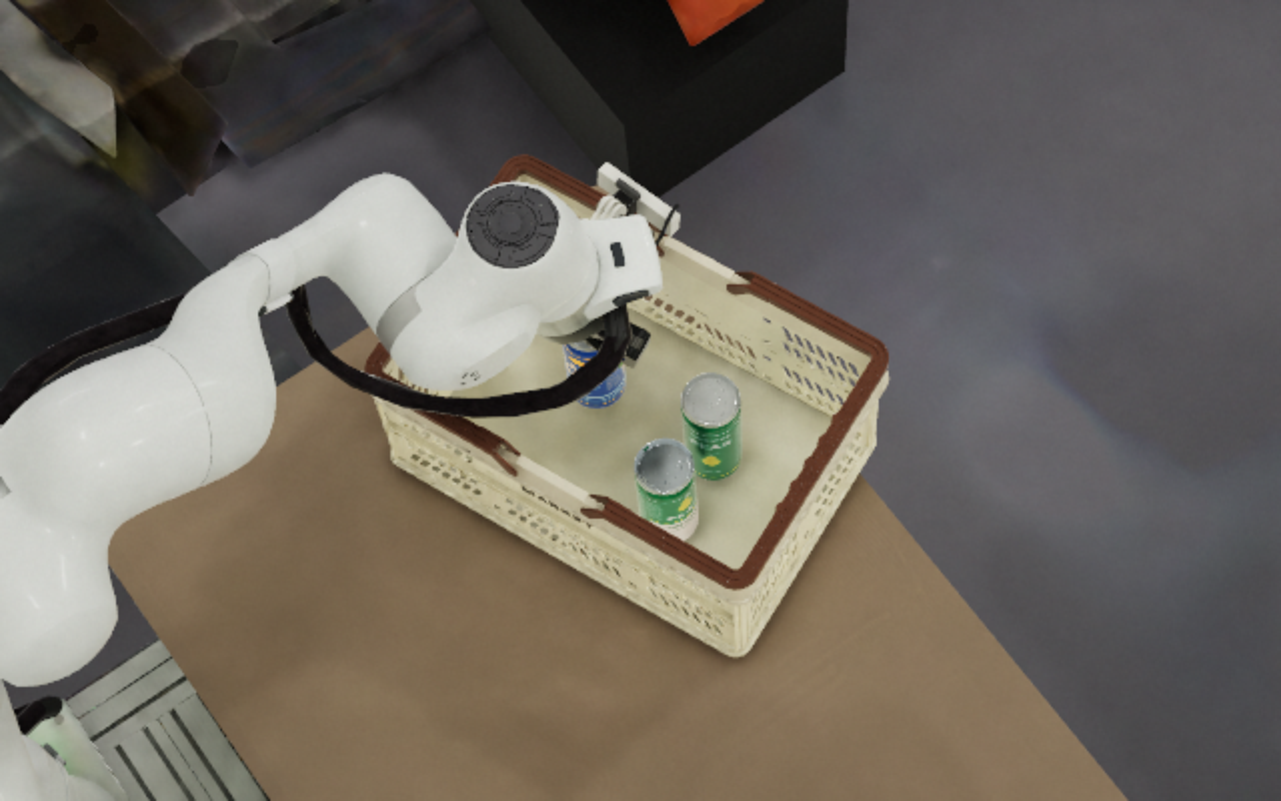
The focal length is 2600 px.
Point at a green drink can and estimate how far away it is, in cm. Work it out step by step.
Location: (655, 459)
Edge pixels: (636, 492), (696, 487)
Apparent size = √((696 - 636)² + (492 - 487)²) = 60 px
True size ≈ 5.2 cm
Distance from the camera = focal length × true size / apparent size = 2600 × 5.2 / 60 = 225.3 cm
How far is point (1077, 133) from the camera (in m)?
3.51
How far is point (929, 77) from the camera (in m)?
3.56
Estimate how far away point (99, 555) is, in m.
1.81
